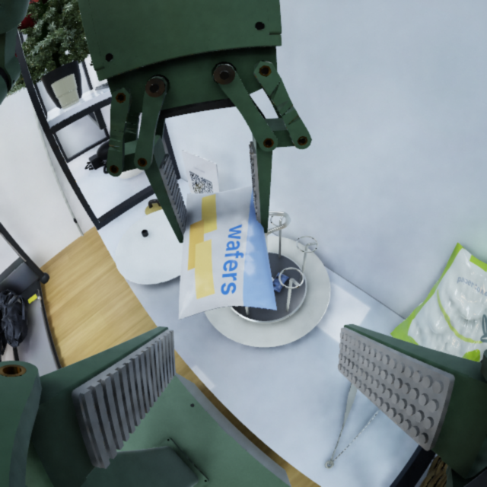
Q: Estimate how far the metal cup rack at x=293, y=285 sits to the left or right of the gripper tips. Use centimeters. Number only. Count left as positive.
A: -9.8
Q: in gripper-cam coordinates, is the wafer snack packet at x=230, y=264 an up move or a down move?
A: up
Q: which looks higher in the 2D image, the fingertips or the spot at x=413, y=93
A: the spot at x=413, y=93
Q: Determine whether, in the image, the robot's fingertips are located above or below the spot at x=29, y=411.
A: above
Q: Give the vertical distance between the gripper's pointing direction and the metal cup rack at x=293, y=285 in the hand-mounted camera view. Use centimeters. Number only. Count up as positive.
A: 1.5
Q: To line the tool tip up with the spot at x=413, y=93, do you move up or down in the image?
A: up
